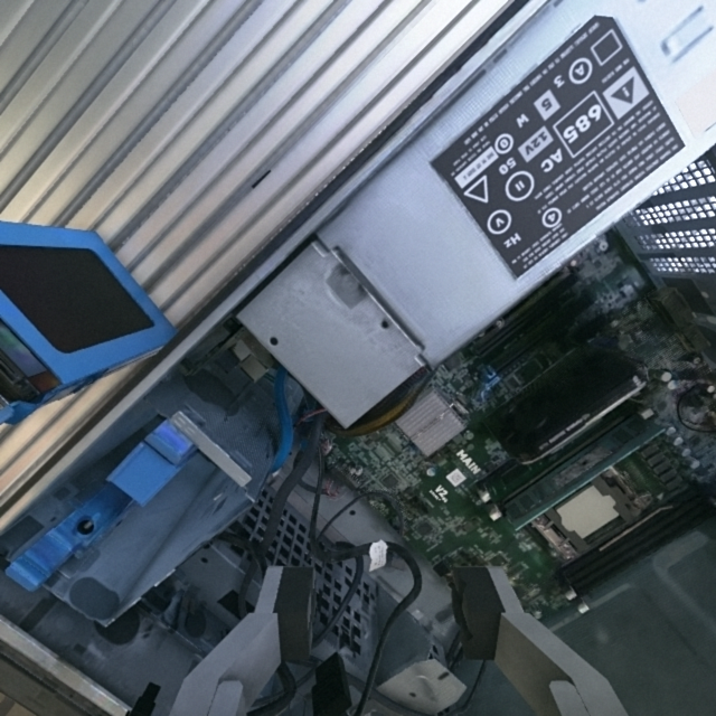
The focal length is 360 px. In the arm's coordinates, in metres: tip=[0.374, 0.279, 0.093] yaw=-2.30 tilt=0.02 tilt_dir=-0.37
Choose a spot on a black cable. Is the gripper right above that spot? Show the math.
Black cable: at (327, 557)
Spot straight below the gripper: (372, 426)
Gap right in the image ≈ -0.027 m
Gap up in the image ≈ -0.064 m
Image right, in the arm's axes = (cos(yaw), sin(yaw)) = (cos(-2.30), sin(-2.30)) = (-0.666, -0.746)
Image up, in the arm's axes = (-sin(yaw), cos(yaw)) = (0.746, -0.666)
Move = gap right × image right + gap up × image up = -0.027 × (-0.666, -0.746) + (-0.064) × (0.746, -0.666) = (-0.030, 0.063) m
New position = tip + move = (0.374, 0.279) + (-0.030, 0.063) = (0.344, 0.342) m
Distance to move = √((-0.030)² + 0.063²) = 0.070 m
Lined up (within 0.02 m)? 0.070 ≥ 0.02, so no
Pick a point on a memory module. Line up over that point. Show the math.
Memory module: at (524, 512)
Spot straight below the gripper: (372, 426)
Gap right in the image ≈ 0.126 m
Gap up in the image ≈ -0.098 m
Image right, in the arm's axes = (cos(yaw), sin(yaw)) = (cos(-2.30), sin(-2.30)) = (-0.666, -0.746)
Image up, in the arm's axes = (-sin(yaw), cos(yaw)) = (0.746, -0.666)
Move = gap right × image right + gap up × image up = 0.126 × (-0.666, -0.746) + (-0.098) × (0.746, -0.666) = (-0.157, -0.029) m
New position = tip + move = (0.374, 0.279) + (-0.157, -0.029) = (0.217, 0.250) m
Distance to move = √((-0.157)² + (-0.029)²) = 0.160 m
Lined up before the move (within 0.02 m)? 0.160 ≥ 0.02, so no
